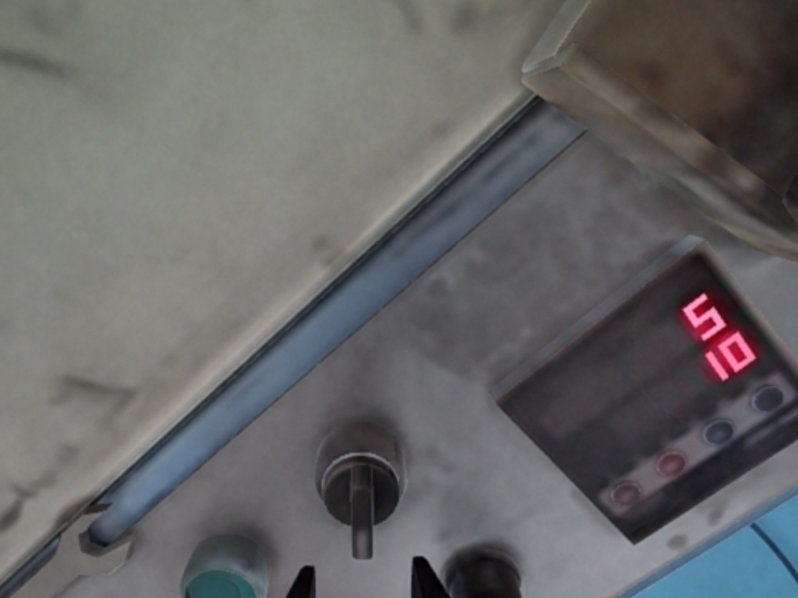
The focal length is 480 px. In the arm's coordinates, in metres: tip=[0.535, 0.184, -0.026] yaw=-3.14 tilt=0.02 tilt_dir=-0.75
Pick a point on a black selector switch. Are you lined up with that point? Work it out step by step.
Black selector switch: pixel (370, 490)
Going straight down, the gripper lands at: (363, 537)
Gap right in the picture ≈ 0.002 m
Gap up in the picture ≈ 0.016 m
Picture right, in the arm's axes = (cos(yaw), sin(yaw)) = (cos(-3.14), sin(-3.14)) = (-1.000, -0.002)
Picture up, in the arm's axes = (-sin(yaw), cos(yaw)) = (0.002, -1.000)
Move = gap right × picture right + gap up × picture up = 0.002 × (-1.000, -0.002) + 0.016 × (0.002, -1.000) = (-0.002, -0.016) m
Goal = tip + move = (0.535, 0.184) + (-0.002, -0.016) = (0.533, 0.168) m
Length of the move = √((-0.002)² + (-0.016)²) = 0.016 m
Lined up (within 0.02 m)? 0.016 < 0.02, so yes
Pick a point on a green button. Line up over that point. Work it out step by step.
Green button: pixel (212, 589)
Going straight down, the gripper lands at: (363, 537)
Gap right in the picture ≈ -0.051 m
Gap up in the picture ≈ -0.039 m
Picture right, in the arm's axes = (cos(yaw), sin(yaw)) = (cos(-3.14), sin(-3.14)) = (-1.000, -0.002)
Picture up, in the arm's axes = (-sin(yaw), cos(yaw)) = (0.002, -1.000)
Move = gap right × picture right + gap up × picture up = -0.051 × (-1.000, -0.002) + (-0.039) × (0.002, -1.000) = (0.051, 0.039) m
Goal = tip + move = (0.535, 0.184) + (0.051, 0.039) = (0.586, 0.223) m
Length of the move = √(0.051² + 0.039²) = 0.064 m
Already lined up (within 0.02 m)? 0.064 ≥ 0.02, so no
